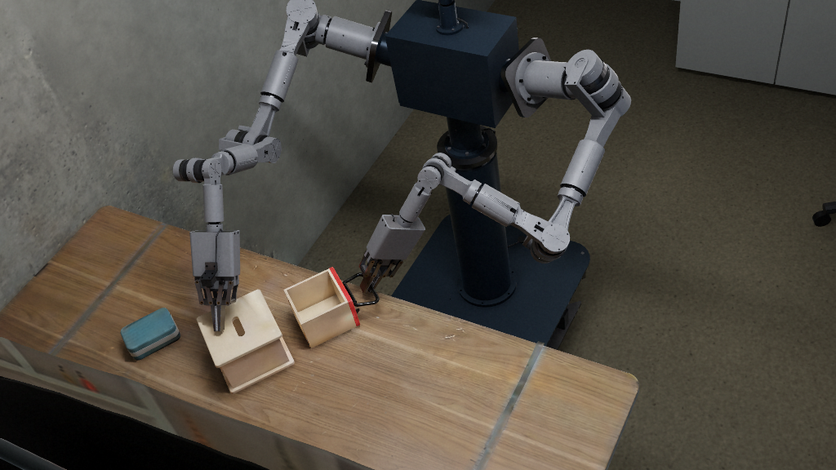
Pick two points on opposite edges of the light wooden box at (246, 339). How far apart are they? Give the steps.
Real size ≈ 14.9 cm
Edges: (212, 357), (277, 325)
Apparent size = √((277 - 212)² + (357 - 325)²) = 72 px
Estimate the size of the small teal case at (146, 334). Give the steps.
Real size ≈ 11.8 cm
Edges: (125, 346), (174, 321)
Apparent size = √((174 - 125)² + (346 - 321)²) = 55 px
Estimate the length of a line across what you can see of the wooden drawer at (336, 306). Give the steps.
Real size ≈ 14.3 cm
Edges: (320, 272), (348, 330)
Apparent size = √((348 - 320)² + (330 - 272)²) = 64 px
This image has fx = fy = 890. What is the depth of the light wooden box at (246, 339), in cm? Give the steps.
Depth = focal length × real size / apparent size = 890 × 14.9 / 72 = 184.2 cm
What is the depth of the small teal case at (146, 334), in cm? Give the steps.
Depth = focal length × real size / apparent size = 890 × 11.8 / 55 = 190.9 cm
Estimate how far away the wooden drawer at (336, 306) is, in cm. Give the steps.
Depth = focal length × real size / apparent size = 890 × 14.3 / 64 = 198.9 cm
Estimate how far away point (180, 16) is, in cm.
247.1
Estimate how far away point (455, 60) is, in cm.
206.4
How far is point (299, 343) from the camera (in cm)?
197.1
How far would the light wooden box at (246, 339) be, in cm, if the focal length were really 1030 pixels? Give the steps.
Depth = focal length × real size / apparent size = 1030 × 14.9 / 72 = 213.2 cm
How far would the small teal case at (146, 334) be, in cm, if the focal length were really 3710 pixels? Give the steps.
Depth = focal length × real size / apparent size = 3710 × 11.8 / 55 = 796.0 cm
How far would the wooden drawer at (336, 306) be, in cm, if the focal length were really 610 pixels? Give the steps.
Depth = focal length × real size / apparent size = 610 × 14.3 / 64 = 136.3 cm
